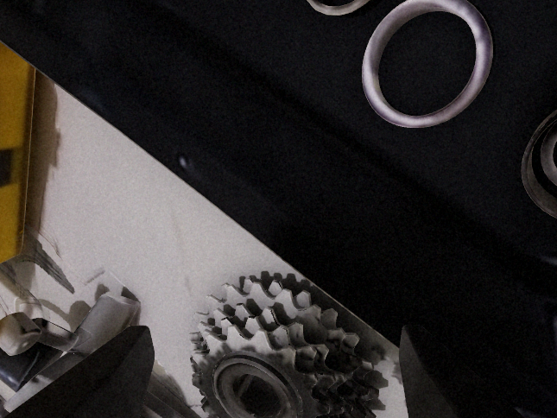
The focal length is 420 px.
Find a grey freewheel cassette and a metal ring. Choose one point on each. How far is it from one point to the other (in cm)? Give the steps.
Grey freewheel cassette: pixel (286, 372), depth ≈ 16.1 cm
Metal ring: pixel (370, 79), depth ≈ 12.9 cm
Offset across the image ≈ 10.4 cm
Depth offset = 16.1 - 12.9 = 3.2 cm
Straight-line distance = sqrt(offset across the image^2 + depth offset^2) = sqrt(10.4^2 + 3.2^2) = 10.9 cm
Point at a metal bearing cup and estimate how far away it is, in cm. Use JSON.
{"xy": [542, 200], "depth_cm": 11.3}
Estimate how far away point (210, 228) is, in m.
0.19
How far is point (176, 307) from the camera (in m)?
0.22
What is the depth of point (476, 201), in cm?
13.2
